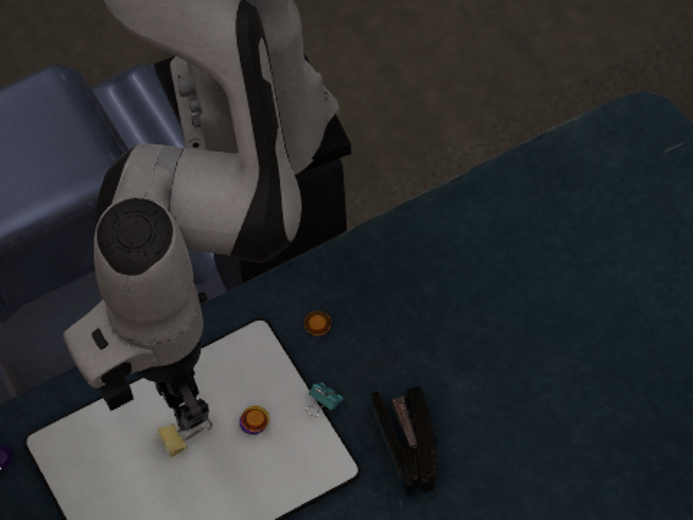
How far back from the lens is the yellow binder clip near <172, 444>? Answer in a sentence. Answer: I'd say 2.16 m.
Range to the teal binder clip near <331, 402>? Tell me briefly. Answer: 2.18 m.
How far does the camera sit from the black stapler near <415, 421>? Answer in a sentence. Answer: The depth is 2.15 m.
I'd like the distance from the camera to the spot at <228, 468>. Tell me briefly. Answer: Approximately 2.15 m.
